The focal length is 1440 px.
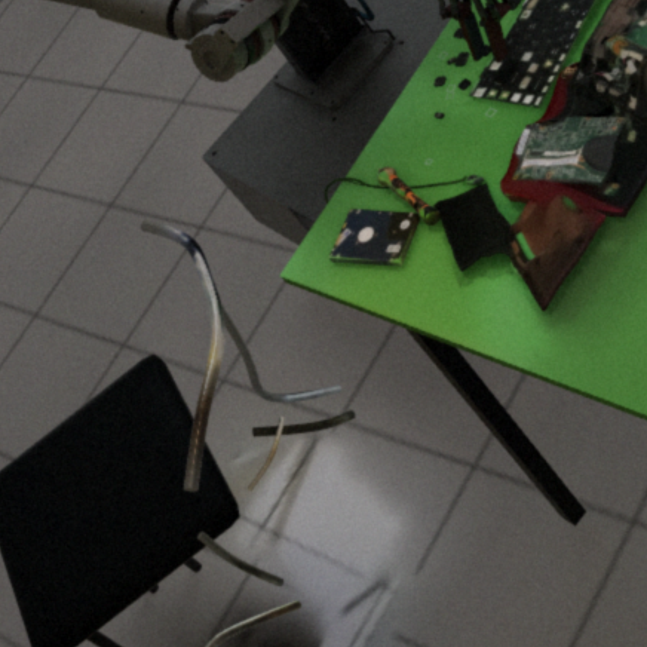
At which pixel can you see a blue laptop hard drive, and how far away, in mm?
(365,233), 1745 mm

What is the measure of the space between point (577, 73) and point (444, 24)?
0.886 meters

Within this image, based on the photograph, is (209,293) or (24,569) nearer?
(209,293)

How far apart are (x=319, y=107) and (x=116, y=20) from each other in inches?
30.09

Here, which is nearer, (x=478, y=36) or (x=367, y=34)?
(x=478, y=36)

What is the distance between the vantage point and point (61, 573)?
7.252ft

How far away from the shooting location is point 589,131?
1.637m

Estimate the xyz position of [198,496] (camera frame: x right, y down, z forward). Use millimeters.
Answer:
(-187, 258, 2159)

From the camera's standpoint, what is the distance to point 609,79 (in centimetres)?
163.7

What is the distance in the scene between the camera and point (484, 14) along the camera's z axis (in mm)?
1713

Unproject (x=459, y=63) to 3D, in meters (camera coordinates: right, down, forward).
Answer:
(0.176, -0.337, 1.844)

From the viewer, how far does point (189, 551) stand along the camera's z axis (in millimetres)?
2128

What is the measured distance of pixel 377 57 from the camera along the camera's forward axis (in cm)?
254.5

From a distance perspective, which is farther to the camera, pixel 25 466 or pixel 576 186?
pixel 25 466

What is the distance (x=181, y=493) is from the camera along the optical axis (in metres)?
2.179

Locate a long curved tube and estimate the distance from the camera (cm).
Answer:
[220, 334], 190.1 cm

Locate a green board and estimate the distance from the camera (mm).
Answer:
(595, 150), 1613 mm

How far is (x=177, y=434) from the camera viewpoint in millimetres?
2252

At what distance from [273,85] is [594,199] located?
119.3 centimetres

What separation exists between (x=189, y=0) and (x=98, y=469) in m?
0.830
